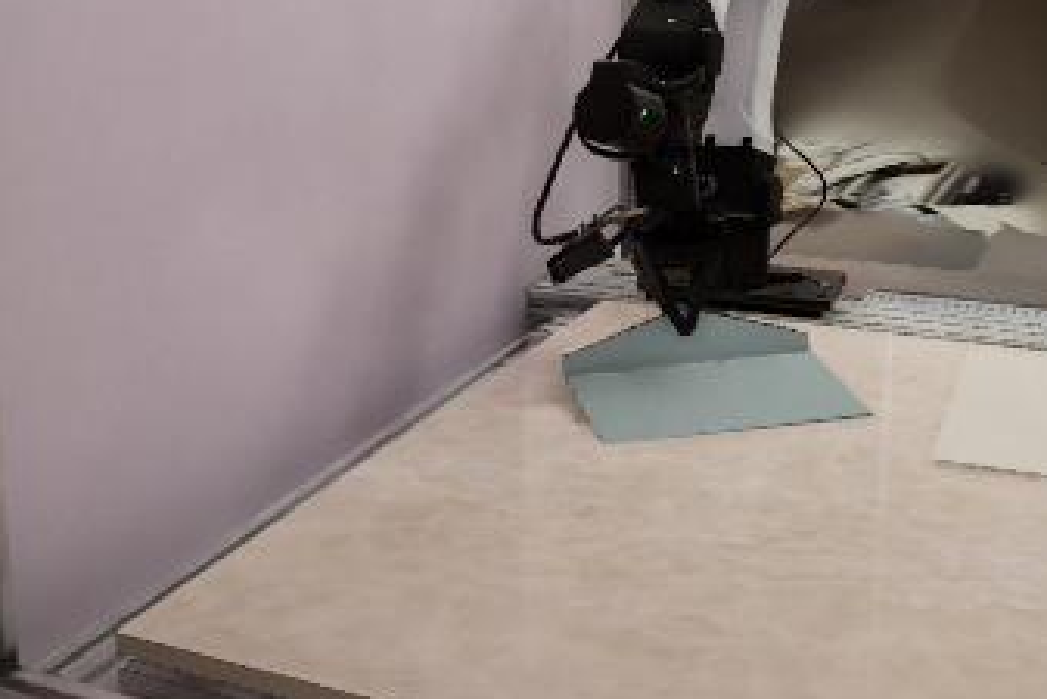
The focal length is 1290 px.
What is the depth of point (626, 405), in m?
1.00
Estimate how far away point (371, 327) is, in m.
1.09
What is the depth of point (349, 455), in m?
1.06
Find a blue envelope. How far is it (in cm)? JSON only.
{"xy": [635, 417], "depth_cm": 98.7}
